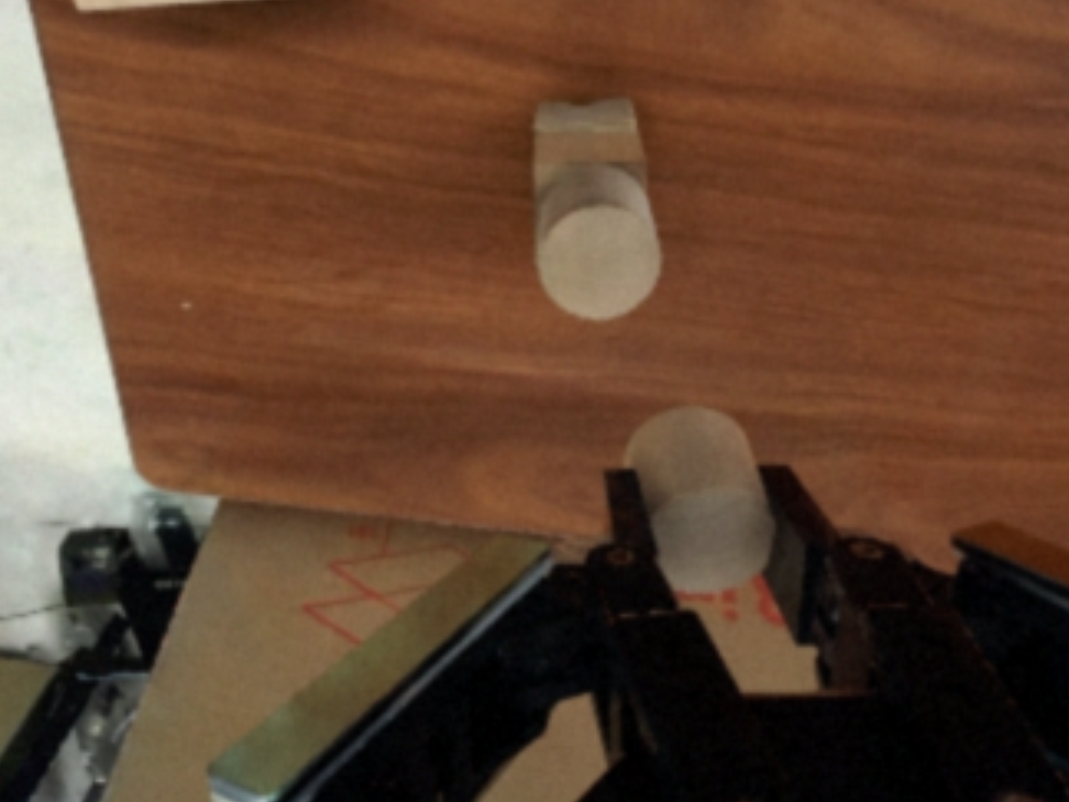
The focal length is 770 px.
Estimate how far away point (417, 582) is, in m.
0.35
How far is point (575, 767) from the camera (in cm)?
30.8
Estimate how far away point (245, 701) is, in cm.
30.8
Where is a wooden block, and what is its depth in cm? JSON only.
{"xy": [562, 156], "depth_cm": 19.9}
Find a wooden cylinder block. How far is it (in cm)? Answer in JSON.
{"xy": [701, 529], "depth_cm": 15.2}
